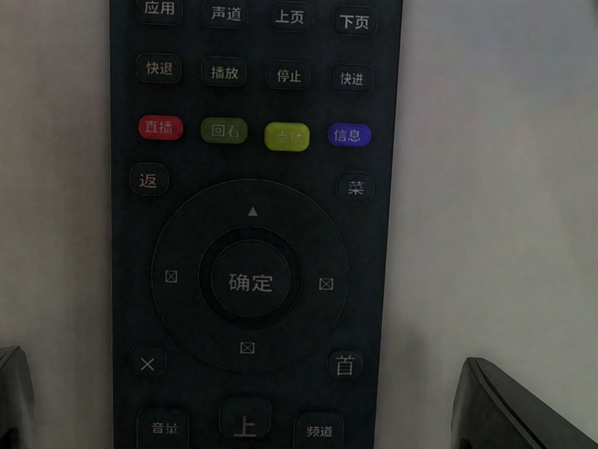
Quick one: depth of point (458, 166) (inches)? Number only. 4.7
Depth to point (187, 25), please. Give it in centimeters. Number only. 9.7
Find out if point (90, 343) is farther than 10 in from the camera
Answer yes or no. No
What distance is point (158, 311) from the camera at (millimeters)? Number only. 104
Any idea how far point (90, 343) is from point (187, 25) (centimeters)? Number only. 6.3
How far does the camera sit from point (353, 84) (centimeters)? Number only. 9.8
